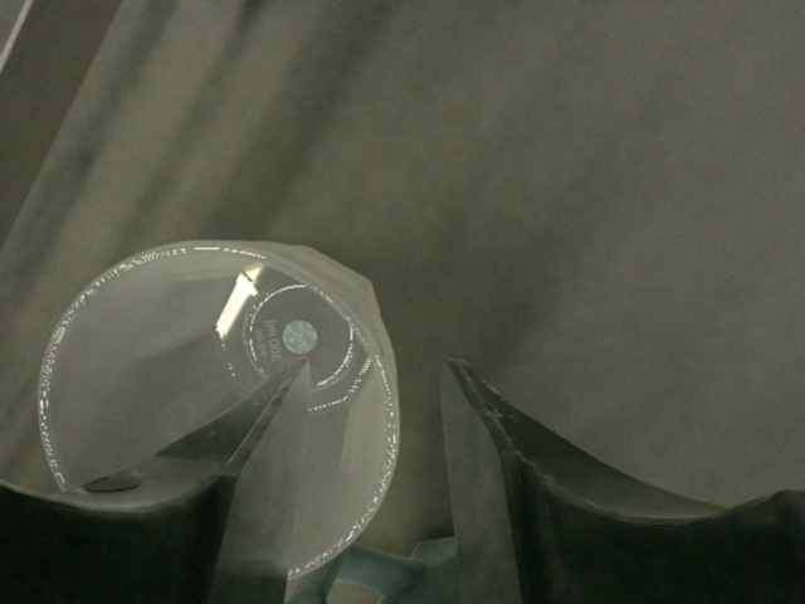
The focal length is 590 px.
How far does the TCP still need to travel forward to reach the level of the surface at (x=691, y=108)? 98 millimeters
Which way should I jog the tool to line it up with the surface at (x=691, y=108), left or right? Right
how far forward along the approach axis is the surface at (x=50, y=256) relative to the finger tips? 76 millimeters
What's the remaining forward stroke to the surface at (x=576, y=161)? 88 millimeters
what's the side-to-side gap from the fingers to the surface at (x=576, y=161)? 69 millimeters to the right
